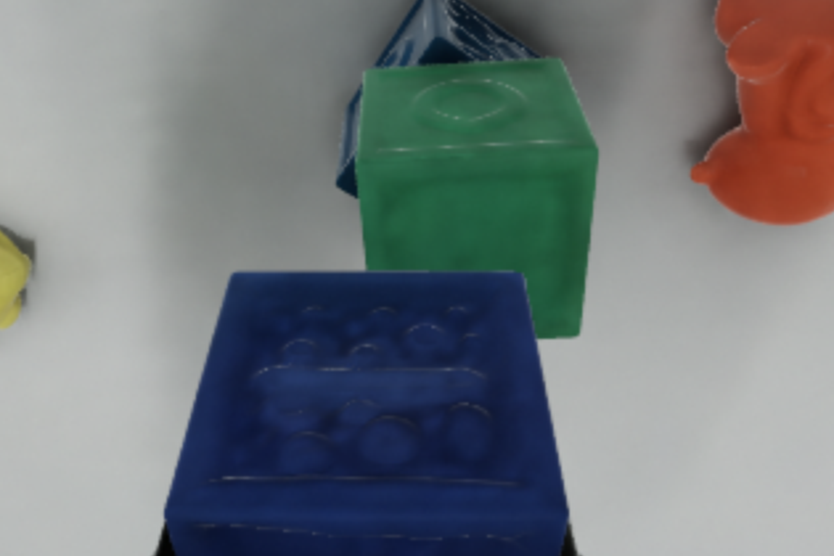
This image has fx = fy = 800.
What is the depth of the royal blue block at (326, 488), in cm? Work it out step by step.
Actual size ≈ 5.3 cm
Endpoints: (169, 488), (563, 488)
Size in pixels = 563 − 169 = 394 px
Distance from the camera = focal length × actual size / size in pixels = 800 × 5.3 / 394 = 10.8 cm
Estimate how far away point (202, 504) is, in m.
0.105
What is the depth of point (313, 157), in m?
0.294
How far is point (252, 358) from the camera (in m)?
0.129
